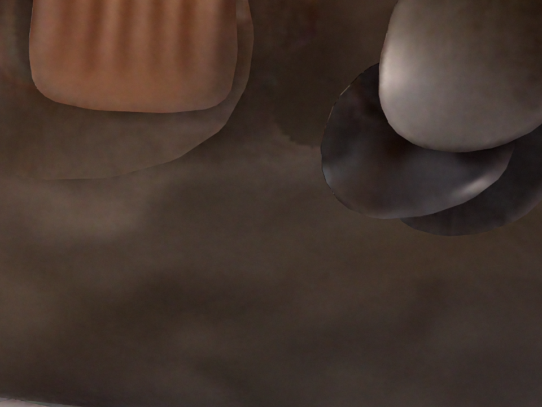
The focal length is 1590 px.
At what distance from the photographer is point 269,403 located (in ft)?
3.03

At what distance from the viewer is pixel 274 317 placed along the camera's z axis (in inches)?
34.63

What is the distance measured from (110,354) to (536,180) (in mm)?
312

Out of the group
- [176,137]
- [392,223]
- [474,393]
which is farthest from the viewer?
[474,393]

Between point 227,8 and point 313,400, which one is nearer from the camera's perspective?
point 227,8

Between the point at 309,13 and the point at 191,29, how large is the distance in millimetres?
72

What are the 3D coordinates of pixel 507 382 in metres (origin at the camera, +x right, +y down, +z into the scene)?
(0.132, 0.099, 0.880)

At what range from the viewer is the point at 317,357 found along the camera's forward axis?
894 mm

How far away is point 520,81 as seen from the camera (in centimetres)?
64.1

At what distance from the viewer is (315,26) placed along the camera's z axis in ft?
2.46

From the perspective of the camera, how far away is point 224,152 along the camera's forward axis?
0.81m

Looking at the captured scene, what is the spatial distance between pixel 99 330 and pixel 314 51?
24.1cm

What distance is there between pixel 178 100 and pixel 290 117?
88mm

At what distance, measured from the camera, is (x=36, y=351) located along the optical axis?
93.0 cm

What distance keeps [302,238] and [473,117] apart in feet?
0.68

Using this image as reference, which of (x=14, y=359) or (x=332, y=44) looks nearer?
(x=332, y=44)

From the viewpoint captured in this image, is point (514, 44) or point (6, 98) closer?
point (514, 44)

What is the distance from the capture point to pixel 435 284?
2.767 ft

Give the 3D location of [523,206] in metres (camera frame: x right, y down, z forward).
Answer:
(0.114, 0.001, 0.717)

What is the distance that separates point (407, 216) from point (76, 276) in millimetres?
260

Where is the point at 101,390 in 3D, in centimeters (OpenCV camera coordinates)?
(-10.1, 11.1, 94.2)

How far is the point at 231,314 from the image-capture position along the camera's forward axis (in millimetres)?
884

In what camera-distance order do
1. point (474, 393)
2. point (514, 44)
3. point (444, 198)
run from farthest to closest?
point (474, 393) → point (444, 198) → point (514, 44)
